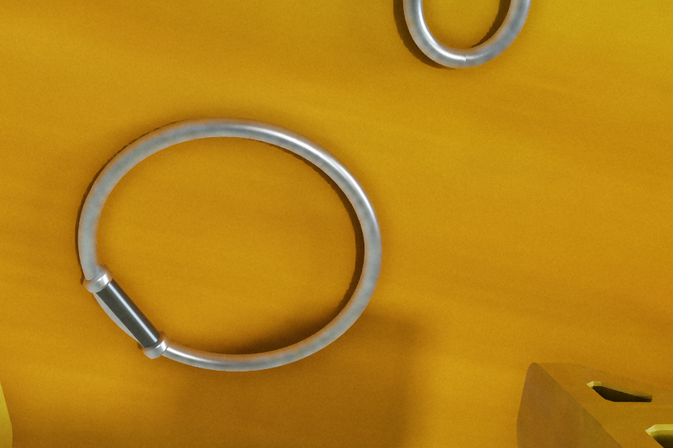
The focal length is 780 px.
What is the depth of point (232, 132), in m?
0.119
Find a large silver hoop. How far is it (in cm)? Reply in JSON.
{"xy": [92, 205], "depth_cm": 12.5}
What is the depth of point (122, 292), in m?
0.136
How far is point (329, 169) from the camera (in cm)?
12.2
